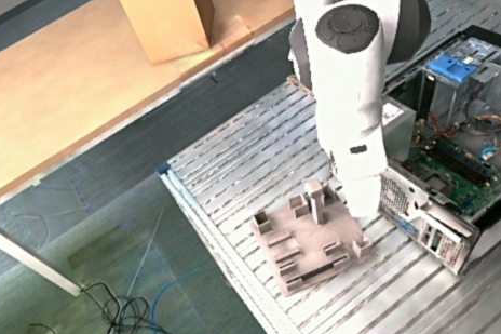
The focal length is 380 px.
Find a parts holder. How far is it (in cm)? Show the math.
Pixel: (313, 224)
Edges: (293, 196), (331, 277)
Size in the image = √((331 - 293)² + (277 - 196)²) = 89 px
Real size ≈ 20.5 cm
Distance = focal length · real size / size in the image = 380 · 20.5 / 89 = 87.5 cm
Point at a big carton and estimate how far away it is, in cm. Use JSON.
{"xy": [174, 24], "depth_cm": 146.9}
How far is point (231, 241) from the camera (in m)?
0.910
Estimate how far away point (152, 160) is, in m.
2.430
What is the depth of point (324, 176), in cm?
94.9
